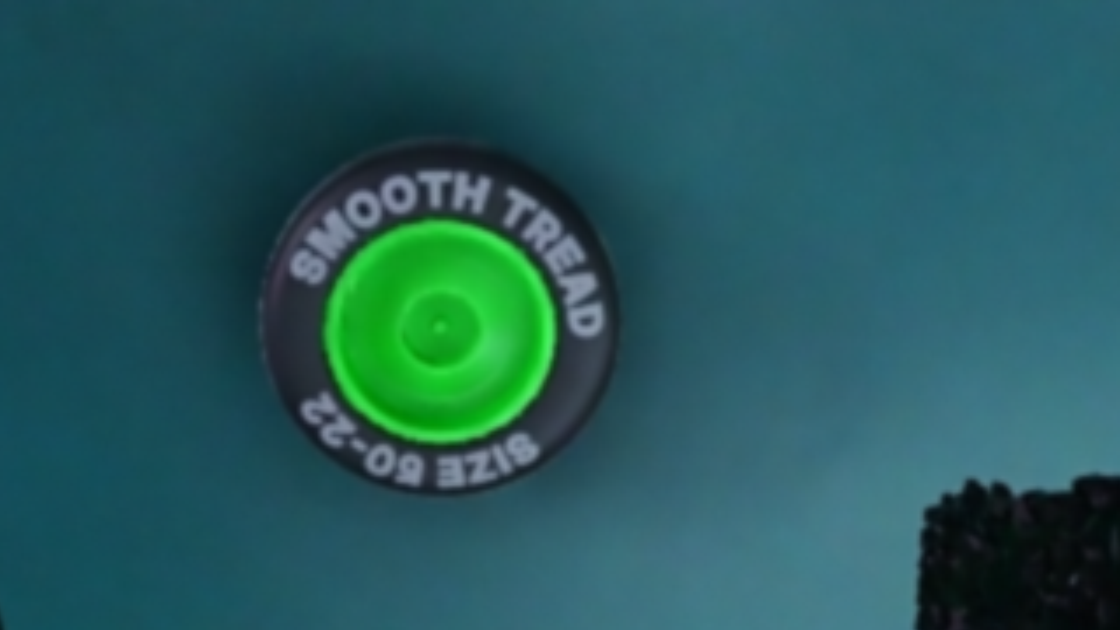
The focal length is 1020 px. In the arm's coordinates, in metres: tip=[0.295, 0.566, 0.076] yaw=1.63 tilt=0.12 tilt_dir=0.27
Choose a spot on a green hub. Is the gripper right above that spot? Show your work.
Green hub: pixel (439, 295)
Spot straight below the gripper: (454, 415)
Offset right in the image ~ -0.003 m
Offset up in the image ~ 0.017 m
Image right, in the arm's axes = (cos(yaw), sin(yaw)) = (cos(1.63), sin(1.63)) = (-0.059, 0.998)
Image up, in the arm's axes = (-sin(yaw), cos(yaw)) = (-0.998, -0.059)
Move = offset right * image right + offset up * image up = -0.003 * (-0.059, 0.998) + 0.017 * (-0.998, -0.059) = (-0.017, -0.004) m
New position = tip + move = (0.295, 0.566) + (-0.017, -0.004) = (0.278, 0.562) m
Length of the move = sqrt((-0.017)**2 + (-0.004)**2) = 0.017 m
Lined up (within 0.02 m)? 0.017 < 0.02, so yes
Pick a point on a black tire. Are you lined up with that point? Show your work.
Black tire: pixel (589, 320)
Spot straight below the gripper: (454, 415)
Offset right in the image ~ 0.018 m
Offset up in the image ~ 0.015 m
Image right, in the arm's axes = (cos(yaw), sin(yaw)) = (cos(1.63), sin(1.63)) = (-0.059, 0.998)
Image up, in the arm's axes = (-sin(yaw), cos(yaw)) = (-0.998, -0.059)
Move = offset right * image right + offset up * image up = 0.018 * (-0.059, 0.998) + 0.015 * (-0.998, -0.059) = (-0.016, 0.017) m
New position = tip + move = (0.295, 0.566) + (-0.016, 0.017) = (0.279, 0.583) m
Length of the move = sqrt((-0.016)**2 + 0.017**2) = 0.023 m
Lined up (within 0.02 m)? 0.023 >= 0.02, so no
